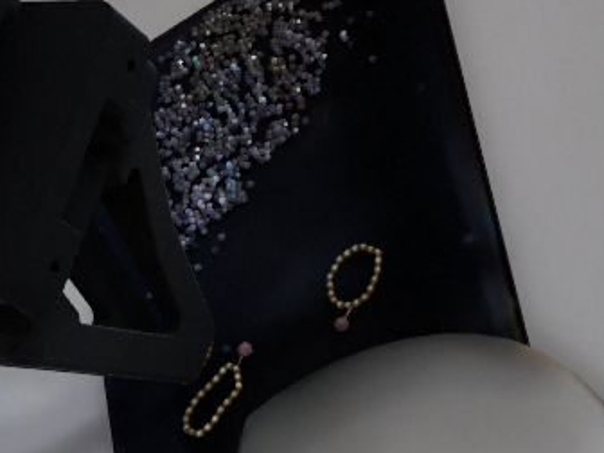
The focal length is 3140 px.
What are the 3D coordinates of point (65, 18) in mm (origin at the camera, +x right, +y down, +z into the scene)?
(-47, -42, 631)

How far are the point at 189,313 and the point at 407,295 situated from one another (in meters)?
0.049

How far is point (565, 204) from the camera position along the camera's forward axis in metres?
0.686

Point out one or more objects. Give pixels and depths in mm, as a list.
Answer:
- black board (421, 211): 706 mm
- gold ring (349, 306): 702 mm

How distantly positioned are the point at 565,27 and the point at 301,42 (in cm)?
7.3

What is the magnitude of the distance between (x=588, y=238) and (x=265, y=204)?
0.092 meters

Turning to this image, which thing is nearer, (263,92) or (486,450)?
(486,450)

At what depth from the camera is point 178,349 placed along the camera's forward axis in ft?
2.288

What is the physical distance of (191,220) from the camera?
74.5cm

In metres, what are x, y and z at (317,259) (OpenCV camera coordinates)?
(0.003, 0.008, 0.718)

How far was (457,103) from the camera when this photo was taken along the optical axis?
71.6 cm

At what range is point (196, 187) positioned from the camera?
74.9cm

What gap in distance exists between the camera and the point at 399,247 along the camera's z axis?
705 millimetres

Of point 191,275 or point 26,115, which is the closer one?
point 26,115

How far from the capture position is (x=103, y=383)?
74.2 centimetres

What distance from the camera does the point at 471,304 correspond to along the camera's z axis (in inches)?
26.93
